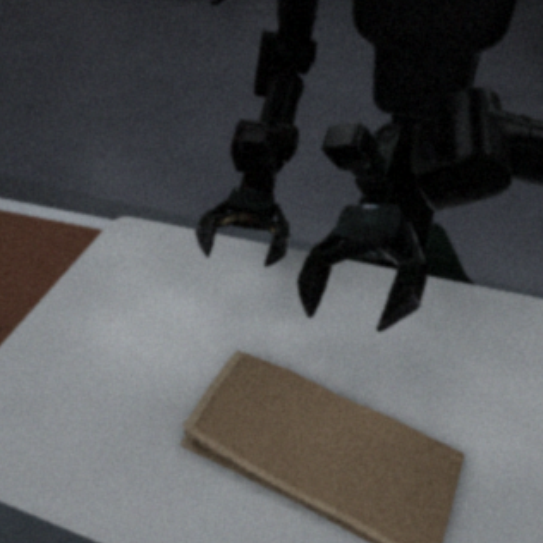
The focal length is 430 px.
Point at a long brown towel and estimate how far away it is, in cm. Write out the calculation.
Location: (394, 502)
Edge pixels: (204, 392), (450, 515)
Size in pixels = √((450 - 204)² + (515 - 392)²) = 275 px
Physical size ≈ 39.0 cm
Distance = focal length × physical size / size in pixels = 430 × 39.0 / 275 = 61.0 cm
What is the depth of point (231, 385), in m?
0.684
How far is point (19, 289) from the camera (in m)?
1.806
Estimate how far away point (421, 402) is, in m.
0.694
